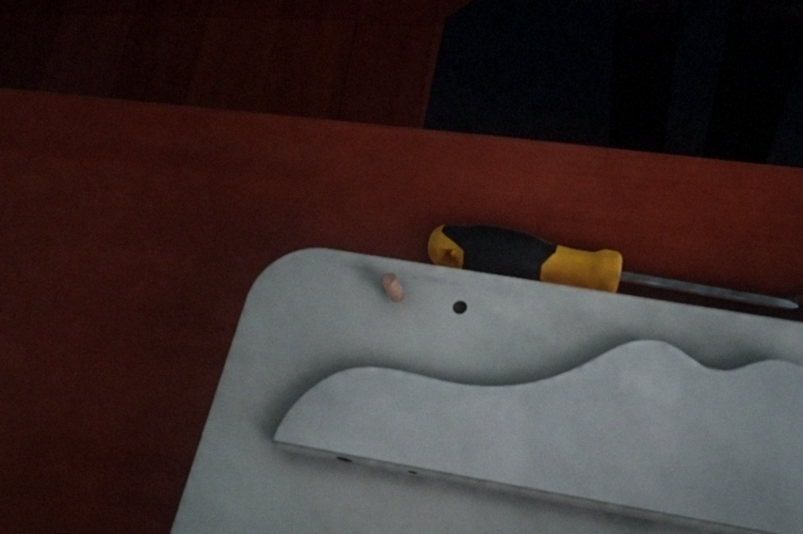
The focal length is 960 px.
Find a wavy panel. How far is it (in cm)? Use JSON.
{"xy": [780, 433], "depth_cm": 42.8}
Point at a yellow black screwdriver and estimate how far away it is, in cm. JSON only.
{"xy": [529, 257], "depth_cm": 54.3}
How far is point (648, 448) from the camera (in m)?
0.432
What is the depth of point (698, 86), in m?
1.121
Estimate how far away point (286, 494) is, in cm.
46.2
